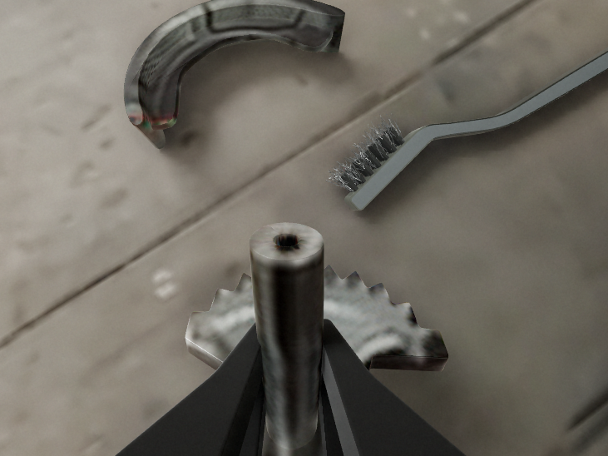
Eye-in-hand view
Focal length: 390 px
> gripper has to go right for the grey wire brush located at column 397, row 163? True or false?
true
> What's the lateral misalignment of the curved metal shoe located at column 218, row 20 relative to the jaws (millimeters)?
37 millimeters left
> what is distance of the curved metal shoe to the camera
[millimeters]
about 187 millimeters
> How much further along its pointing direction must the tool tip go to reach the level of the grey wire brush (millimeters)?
about 89 millimeters
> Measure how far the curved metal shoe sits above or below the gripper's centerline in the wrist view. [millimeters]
86 millimeters up
